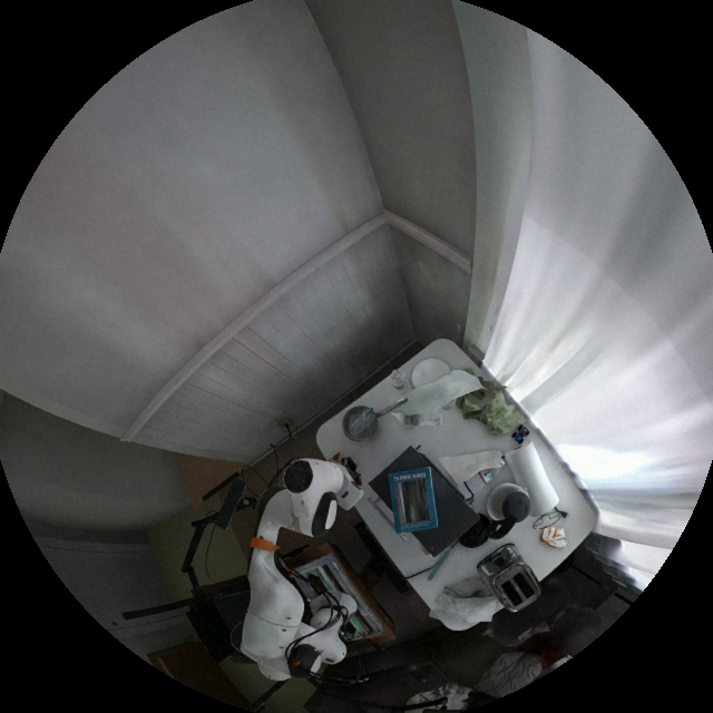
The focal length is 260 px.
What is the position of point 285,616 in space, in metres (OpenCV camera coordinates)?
(-0.132, 0.487, 0.286)

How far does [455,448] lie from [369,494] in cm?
40.2

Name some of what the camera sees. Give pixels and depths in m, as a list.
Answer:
- silver toaster (518, 588): 0.479 m
- white roll (529, 464): 0.718 m
- white napkin (465, 469): 0.878 m
- crumpled white paper towel (450, 605): 0.623 m
- blue box (412, 518): 0.665 m

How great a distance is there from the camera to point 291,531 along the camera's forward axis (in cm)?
163.7

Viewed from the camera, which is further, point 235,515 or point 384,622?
point 235,515

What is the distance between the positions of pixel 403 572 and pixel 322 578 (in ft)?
1.215

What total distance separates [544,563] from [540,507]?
319mm

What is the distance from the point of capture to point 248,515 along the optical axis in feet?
5.846

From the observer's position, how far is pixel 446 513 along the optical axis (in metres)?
0.679

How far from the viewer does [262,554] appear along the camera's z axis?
1.338ft

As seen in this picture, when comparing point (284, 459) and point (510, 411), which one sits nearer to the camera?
point (510, 411)

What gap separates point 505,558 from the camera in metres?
0.597

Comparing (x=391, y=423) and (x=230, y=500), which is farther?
(x=391, y=423)

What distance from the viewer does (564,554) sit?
22.51 inches

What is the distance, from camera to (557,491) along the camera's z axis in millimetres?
711

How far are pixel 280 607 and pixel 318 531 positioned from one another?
188 mm

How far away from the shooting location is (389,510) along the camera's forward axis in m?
0.909

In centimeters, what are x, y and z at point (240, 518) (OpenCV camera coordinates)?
(-103.3, 143.8, 178.7)
